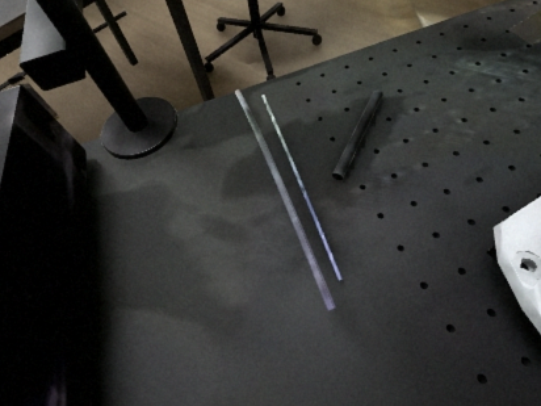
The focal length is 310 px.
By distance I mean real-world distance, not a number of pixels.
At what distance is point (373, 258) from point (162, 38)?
1964 mm

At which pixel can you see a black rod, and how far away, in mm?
[357,134], 291 mm

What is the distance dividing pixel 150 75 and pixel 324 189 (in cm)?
164.6

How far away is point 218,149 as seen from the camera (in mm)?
313

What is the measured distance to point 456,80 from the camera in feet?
1.063

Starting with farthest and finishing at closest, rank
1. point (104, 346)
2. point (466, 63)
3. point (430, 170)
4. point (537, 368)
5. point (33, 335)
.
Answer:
1. point (466, 63)
2. point (430, 170)
3. point (104, 346)
4. point (537, 368)
5. point (33, 335)

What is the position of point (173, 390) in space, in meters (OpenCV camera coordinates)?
(-0.068, 0.127, 0.217)

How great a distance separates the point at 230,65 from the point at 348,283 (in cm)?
156.8

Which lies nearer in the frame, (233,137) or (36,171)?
(36,171)

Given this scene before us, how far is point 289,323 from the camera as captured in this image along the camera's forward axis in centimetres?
23.1

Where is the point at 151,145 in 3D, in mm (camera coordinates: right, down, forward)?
(-128, -63, 316)

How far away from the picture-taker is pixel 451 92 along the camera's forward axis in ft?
1.041

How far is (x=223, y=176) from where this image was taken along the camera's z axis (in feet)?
0.972

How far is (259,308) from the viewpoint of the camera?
0.237 meters

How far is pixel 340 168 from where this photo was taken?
275mm

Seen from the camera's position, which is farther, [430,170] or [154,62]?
[154,62]

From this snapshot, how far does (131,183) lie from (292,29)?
58.02 inches

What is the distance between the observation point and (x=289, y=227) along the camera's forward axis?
26.5 cm
